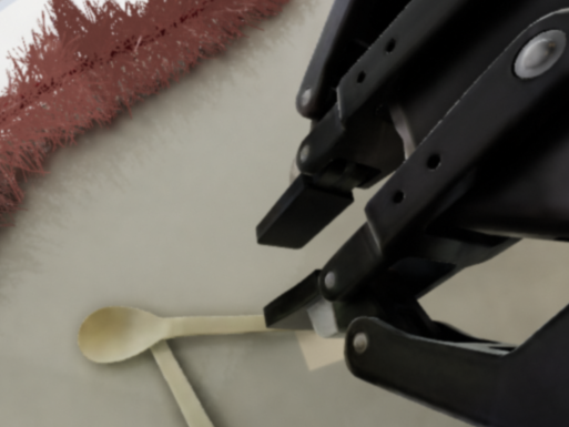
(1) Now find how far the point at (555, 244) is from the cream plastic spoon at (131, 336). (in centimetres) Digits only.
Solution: 28.4
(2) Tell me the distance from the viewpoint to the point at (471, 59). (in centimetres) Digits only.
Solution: 7.4
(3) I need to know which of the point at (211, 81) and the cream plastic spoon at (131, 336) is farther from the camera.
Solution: point at (211, 81)
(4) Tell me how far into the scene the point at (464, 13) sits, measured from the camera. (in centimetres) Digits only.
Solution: 7.3
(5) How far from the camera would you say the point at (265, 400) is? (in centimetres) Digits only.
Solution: 18.7
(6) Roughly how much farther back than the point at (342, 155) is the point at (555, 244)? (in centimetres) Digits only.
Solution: 14.3
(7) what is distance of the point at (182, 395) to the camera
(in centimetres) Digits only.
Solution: 17.8
